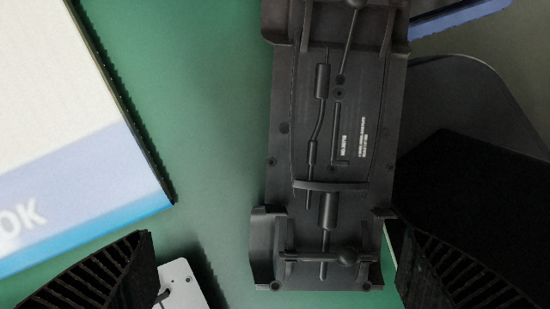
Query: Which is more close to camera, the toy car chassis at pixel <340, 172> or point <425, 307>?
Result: Point <425, 307> is closer to the camera.
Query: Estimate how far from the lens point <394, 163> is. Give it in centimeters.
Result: I'd say 20.1 cm.
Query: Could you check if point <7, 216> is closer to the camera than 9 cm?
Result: No
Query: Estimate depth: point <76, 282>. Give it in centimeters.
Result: I'd estimate 11.5 cm.
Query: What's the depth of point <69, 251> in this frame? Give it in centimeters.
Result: Roughly 23.3 cm from the viewpoint.
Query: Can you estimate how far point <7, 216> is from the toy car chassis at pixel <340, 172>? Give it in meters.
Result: roughly 0.189 m
